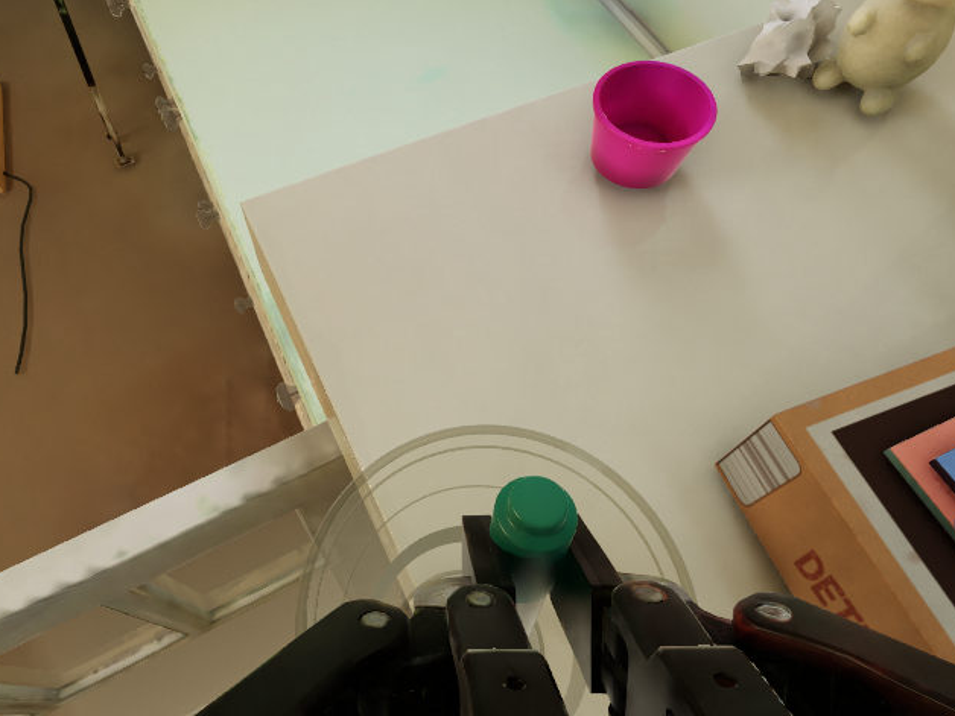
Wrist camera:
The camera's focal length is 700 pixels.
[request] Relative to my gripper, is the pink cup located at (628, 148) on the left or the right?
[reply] Looks like right.
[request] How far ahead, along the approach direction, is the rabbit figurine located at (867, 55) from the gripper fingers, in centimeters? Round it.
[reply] Looks like 21 centimeters.
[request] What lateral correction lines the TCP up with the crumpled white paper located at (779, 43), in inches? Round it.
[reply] Close to 6 inches right.
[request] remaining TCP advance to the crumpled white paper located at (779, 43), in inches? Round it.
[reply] Estimated 9 inches.
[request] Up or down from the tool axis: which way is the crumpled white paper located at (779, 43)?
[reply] It's up.
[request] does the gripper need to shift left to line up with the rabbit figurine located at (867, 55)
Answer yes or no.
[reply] No.
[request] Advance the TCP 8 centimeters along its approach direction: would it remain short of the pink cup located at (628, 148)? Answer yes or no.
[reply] Yes.
